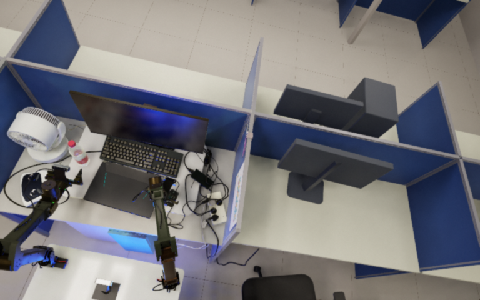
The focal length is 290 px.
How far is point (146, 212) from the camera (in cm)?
154.4
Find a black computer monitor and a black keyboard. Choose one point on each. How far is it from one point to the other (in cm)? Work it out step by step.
Black computer monitor: at (146, 125), depth ≈ 143.7 cm
Black keyboard: at (115, 150), depth ≈ 165.6 cm
Gap in the image plane ≈ 27.5 cm
Depth gap = 165.6 − 143.7 = 21.9 cm
Total distance = √(gap in the image plane² + depth gap²) = √(27.5² + 21.9²) = 35.2 cm
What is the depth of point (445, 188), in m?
1.705
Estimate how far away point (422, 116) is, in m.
2.015
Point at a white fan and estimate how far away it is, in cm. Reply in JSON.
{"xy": [45, 142], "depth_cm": 146.7}
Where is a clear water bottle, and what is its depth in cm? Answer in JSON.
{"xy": [77, 155], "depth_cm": 149.0}
